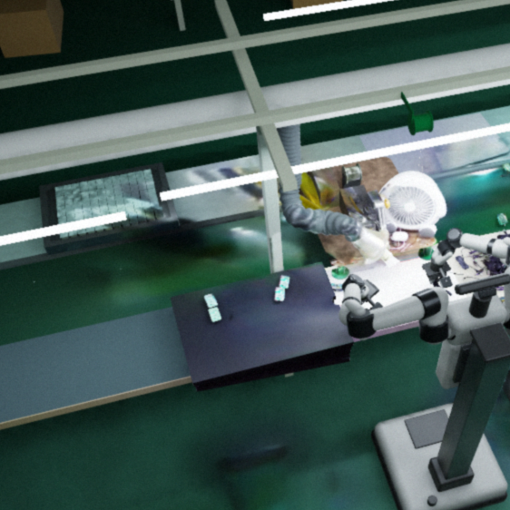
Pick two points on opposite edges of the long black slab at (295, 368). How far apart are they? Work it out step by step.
True size ≈ 60.0 cm
Edge pixels: (196, 390), (350, 357)
Size in pixels = √((350 - 196)² + (390 - 357)²) = 157 px
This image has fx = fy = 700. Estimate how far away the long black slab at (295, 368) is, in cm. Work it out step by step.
Depth = focal length × true size / size in pixels = 700 × 60.0 / 157 = 267.5 cm
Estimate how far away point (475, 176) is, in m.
3.36
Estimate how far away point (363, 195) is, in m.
3.01
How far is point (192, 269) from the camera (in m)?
3.02
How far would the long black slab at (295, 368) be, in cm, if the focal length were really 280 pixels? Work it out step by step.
Depth = focal length × true size / size in pixels = 280 × 60.0 / 157 = 107.0 cm
